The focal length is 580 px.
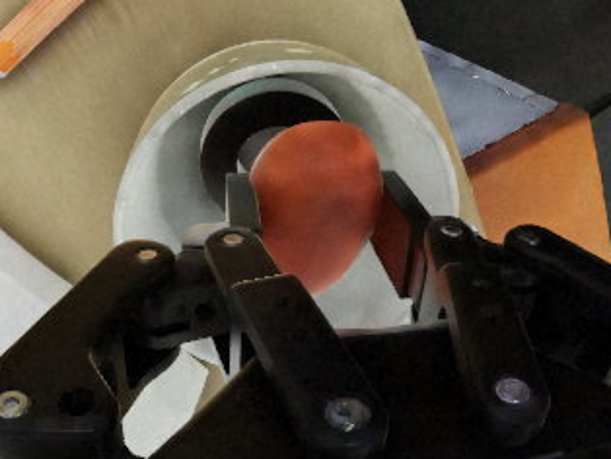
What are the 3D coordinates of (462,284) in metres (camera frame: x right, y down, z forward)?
(0.029, 0.011, 0.105)

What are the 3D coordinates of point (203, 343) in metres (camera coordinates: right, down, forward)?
(-0.037, 0.043, 0.214)

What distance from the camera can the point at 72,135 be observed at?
9.89 inches

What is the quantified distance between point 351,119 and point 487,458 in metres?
0.198

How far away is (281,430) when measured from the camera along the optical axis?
0.081m

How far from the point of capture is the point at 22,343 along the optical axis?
3.42 inches

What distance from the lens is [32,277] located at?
0.256 meters

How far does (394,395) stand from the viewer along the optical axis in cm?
8.9

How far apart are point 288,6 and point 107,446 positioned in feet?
0.695

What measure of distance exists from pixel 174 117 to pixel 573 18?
1.092m

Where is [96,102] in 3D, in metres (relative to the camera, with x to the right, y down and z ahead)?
(-0.095, -0.057, 0.246)

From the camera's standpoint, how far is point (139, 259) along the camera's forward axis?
11.4cm

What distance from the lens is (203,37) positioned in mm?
242

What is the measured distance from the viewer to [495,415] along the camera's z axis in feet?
0.253

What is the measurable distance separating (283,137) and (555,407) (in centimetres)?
9.3

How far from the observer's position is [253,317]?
0.094 metres

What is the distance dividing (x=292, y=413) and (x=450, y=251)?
59mm
